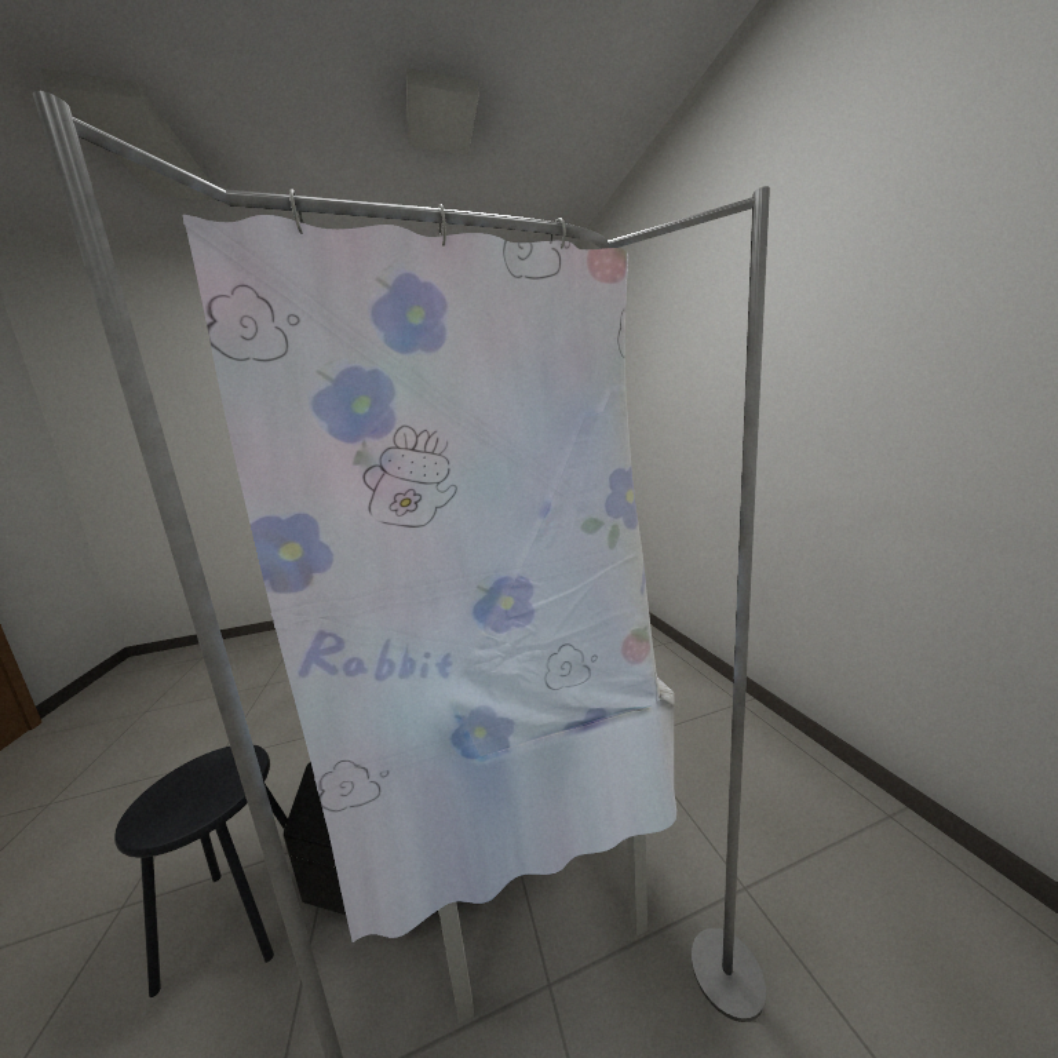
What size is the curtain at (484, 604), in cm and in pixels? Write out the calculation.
True span ~ 116.3 cm
Opposite edges: (403, 227), (542, 874)
Apparent span = sqrt((542 - 403)**2 + (874 - 227)**2) = 662 px
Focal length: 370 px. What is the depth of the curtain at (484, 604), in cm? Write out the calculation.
Depth = focal length * true span / apparent span = 370 * 116.3 / 662 = 65.0 cm
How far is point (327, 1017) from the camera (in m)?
0.598
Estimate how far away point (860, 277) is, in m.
1.184
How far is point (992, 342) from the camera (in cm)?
94.0
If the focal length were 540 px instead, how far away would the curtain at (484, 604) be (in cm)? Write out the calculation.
Depth = focal length * true span / apparent span = 540 * 116.3 / 662 = 94.9 cm
